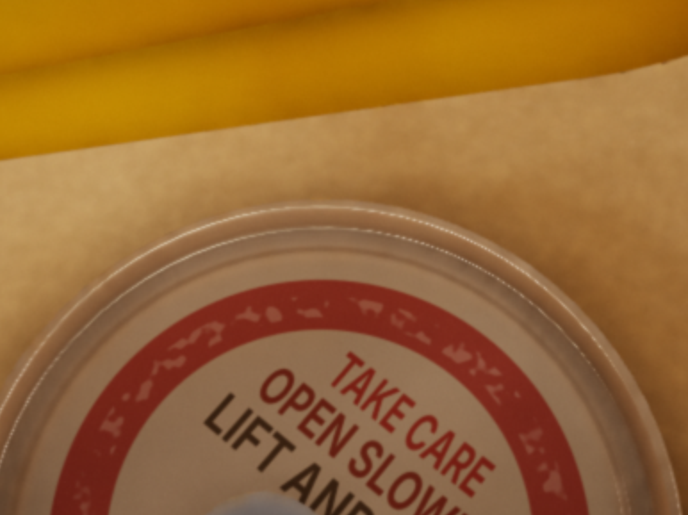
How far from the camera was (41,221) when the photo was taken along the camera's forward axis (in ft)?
0.549

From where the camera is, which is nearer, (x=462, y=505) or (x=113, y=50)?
(x=462, y=505)

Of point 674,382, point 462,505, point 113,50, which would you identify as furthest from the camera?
point 113,50

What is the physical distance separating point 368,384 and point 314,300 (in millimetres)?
11

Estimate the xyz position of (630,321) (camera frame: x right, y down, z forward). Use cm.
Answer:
(3.9, 0.9, 16.5)

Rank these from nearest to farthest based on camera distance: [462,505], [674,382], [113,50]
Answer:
1. [462,505]
2. [674,382]
3. [113,50]

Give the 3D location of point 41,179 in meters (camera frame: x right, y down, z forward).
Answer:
(-0.042, -0.011, 0.169)

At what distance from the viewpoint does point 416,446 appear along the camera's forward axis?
0.426 ft

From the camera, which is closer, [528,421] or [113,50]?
[528,421]

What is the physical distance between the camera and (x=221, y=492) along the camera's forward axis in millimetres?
128

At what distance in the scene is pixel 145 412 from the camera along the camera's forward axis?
131 mm

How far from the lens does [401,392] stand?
0.132 metres

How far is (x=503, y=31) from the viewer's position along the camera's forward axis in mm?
186

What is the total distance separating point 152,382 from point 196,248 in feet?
0.054

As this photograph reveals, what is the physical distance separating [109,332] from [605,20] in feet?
0.314

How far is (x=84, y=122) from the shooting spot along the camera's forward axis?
0.179 m

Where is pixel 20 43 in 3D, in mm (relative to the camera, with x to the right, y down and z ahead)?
(-47, -31, 176)

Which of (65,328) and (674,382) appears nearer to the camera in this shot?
(65,328)

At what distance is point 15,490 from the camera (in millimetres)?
128

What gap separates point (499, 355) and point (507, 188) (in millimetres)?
43

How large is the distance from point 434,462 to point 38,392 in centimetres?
4.4

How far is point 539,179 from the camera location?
6.75 inches

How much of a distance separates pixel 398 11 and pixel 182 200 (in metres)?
0.047
